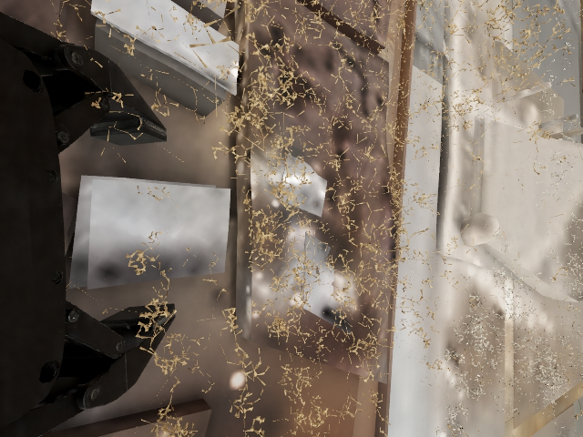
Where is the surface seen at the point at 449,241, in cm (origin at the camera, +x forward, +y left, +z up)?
(40.1, -22.8, -3.4)

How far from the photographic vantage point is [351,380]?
259 mm

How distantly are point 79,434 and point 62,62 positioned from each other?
0.18 metres

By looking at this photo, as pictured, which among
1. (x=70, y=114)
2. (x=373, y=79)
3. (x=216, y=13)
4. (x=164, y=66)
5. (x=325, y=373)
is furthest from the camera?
(x=373, y=79)

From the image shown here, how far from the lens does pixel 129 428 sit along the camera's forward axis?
5.98 inches

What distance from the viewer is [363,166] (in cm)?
25.0

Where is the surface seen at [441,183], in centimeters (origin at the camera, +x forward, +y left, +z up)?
(40.0, -21.6, 5.0)

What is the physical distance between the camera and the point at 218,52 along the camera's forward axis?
0.17 meters

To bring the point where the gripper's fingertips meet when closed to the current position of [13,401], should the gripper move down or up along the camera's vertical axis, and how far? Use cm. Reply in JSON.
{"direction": "down", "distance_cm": 3.0}

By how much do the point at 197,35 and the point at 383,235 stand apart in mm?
209

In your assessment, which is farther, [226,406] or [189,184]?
[226,406]

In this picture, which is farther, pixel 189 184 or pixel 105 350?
pixel 189 184

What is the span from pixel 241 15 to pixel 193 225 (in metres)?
0.16

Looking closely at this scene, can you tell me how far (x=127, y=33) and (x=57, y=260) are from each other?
142 millimetres

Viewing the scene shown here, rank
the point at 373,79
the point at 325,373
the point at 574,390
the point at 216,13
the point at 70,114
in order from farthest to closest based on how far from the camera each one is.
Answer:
the point at 574,390 > the point at 373,79 > the point at 325,373 > the point at 216,13 > the point at 70,114

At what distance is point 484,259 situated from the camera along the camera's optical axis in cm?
45.3

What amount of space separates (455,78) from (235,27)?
379 millimetres

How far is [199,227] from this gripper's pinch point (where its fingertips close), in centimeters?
2.0

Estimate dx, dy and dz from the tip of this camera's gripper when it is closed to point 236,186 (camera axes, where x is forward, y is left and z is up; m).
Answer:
(0.051, -0.032, 0.028)

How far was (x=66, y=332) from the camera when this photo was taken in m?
0.08

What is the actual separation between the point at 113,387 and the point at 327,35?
0.28 metres

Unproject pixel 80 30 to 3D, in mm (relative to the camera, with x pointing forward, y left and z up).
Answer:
(166, 126, 112)

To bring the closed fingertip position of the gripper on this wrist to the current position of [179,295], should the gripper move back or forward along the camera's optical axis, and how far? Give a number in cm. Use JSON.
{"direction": "forward", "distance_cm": 2.4}

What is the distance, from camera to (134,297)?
0.556 ft

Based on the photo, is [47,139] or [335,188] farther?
[335,188]

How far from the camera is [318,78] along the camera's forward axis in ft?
0.75

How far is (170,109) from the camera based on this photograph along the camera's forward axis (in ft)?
0.62
